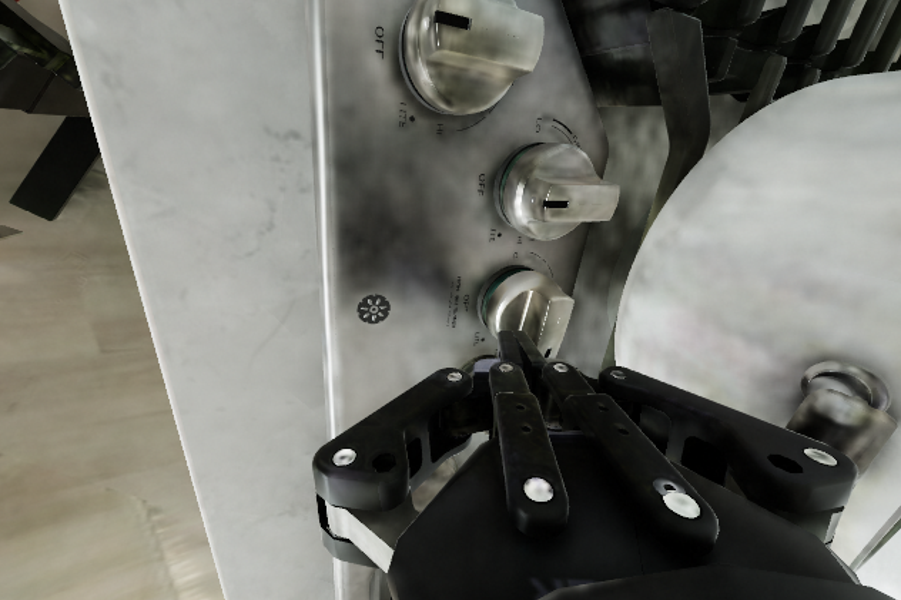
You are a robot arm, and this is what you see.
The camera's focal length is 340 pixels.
Q1. Determine the physical width of the stove knob @ [532, 194].
A1. 4 cm or so.

